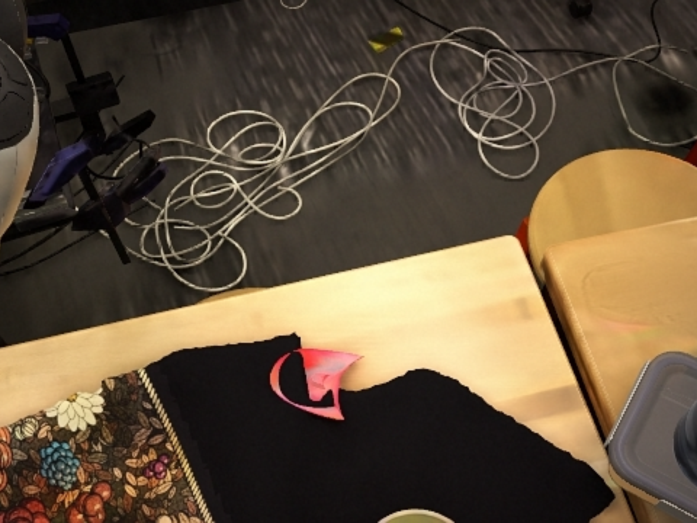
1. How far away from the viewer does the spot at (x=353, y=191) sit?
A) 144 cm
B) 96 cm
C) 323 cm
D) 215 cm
D
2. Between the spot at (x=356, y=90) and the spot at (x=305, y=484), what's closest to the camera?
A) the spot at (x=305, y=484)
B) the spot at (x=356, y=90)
A
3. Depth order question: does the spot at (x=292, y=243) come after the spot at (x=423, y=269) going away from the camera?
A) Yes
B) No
A
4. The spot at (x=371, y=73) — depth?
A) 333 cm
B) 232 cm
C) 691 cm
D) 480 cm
B
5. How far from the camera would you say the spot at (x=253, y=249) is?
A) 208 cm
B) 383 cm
A
